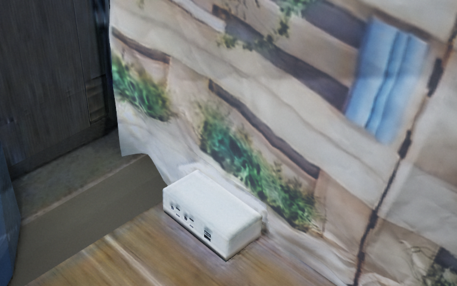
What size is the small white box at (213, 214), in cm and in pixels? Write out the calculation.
Physical size: about 14.5 cm
Endpoints: (174, 182), (249, 243)
Apparent size = sqrt((249 - 174)^2 + (243 - 182)^2) = 97 px
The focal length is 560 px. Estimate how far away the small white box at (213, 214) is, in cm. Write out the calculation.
Depth = focal length * physical size / apparent size = 560 * 14.5 / 97 = 83.7 cm
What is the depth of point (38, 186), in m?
2.143
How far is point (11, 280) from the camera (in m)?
1.792
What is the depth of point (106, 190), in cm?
213.9
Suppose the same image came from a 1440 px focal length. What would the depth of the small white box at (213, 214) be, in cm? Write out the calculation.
Depth = focal length * physical size / apparent size = 1440 * 14.5 / 97 = 215.3 cm
